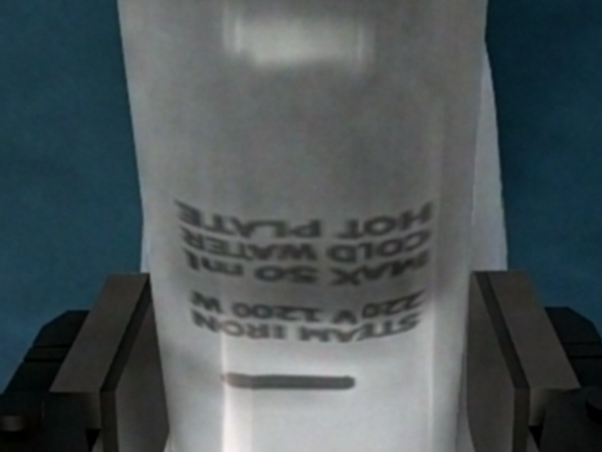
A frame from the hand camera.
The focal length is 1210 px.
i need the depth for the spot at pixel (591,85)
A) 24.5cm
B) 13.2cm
A)

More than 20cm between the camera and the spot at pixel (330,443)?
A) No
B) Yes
A)

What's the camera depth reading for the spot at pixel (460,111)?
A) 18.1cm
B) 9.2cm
B)

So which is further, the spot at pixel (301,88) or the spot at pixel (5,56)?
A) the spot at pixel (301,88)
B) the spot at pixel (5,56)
B)

